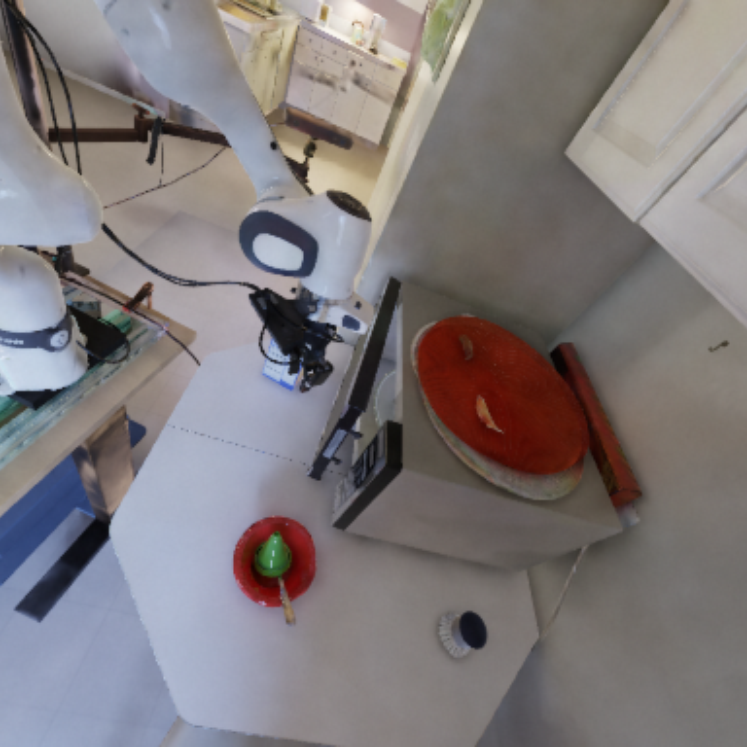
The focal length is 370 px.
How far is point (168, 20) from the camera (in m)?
0.351
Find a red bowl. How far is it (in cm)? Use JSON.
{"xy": [300, 574], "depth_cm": 67.4}
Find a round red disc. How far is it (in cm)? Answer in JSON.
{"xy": [510, 401], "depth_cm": 75.1}
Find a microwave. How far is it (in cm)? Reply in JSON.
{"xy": [393, 483], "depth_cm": 59.8}
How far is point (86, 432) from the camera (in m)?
0.730
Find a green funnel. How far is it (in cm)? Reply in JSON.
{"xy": [271, 553], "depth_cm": 65.5}
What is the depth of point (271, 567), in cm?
65.8
